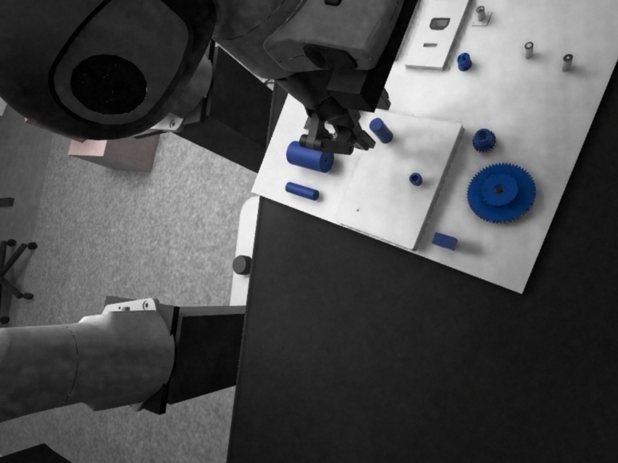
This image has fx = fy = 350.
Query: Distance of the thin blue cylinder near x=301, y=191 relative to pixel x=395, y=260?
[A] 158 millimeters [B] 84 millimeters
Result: A
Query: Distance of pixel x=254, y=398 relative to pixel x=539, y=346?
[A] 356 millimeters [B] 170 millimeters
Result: A
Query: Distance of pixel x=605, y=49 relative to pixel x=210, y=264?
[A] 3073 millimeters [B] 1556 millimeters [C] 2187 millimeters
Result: B
